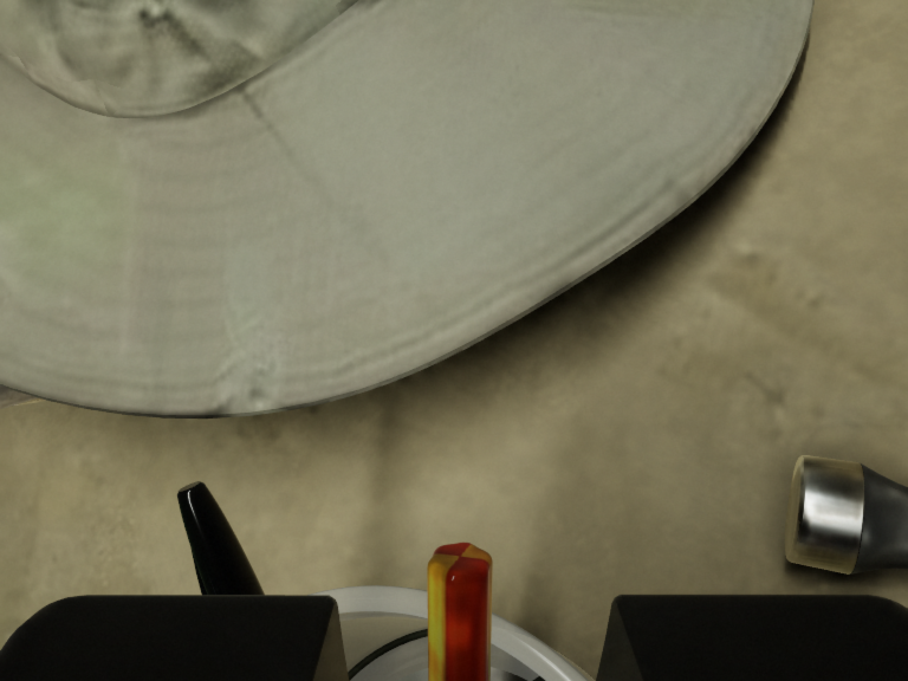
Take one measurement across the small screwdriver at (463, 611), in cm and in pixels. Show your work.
Physical span ≈ 1.1 cm
Edges: (427, 611), (491, 611)
Span in the image = 491 - 427 = 64 px
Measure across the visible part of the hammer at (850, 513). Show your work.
Physical span ≈ 2.4 cm
Edges: (842, 573), (858, 462)
Span in the image = sqrt((858 - 842)^2 + (573 - 462)^2) = 112 px
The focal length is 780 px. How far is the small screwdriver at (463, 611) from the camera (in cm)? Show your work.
Depth = focal length * physical span / span in the image = 780 * 1.1 / 64 = 13.4 cm
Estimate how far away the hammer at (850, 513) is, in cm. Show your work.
Depth = focal length * physical span / span in the image = 780 * 2.4 / 112 = 16.7 cm
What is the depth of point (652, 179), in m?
0.19
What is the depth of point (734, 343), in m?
0.20
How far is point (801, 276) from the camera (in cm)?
20.5
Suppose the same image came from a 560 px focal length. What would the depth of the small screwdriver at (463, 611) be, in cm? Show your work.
Depth = focal length * physical span / span in the image = 560 * 1.1 / 64 = 9.6 cm
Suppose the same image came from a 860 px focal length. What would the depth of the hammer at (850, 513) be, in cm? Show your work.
Depth = focal length * physical span / span in the image = 860 * 2.4 / 112 = 18.4 cm
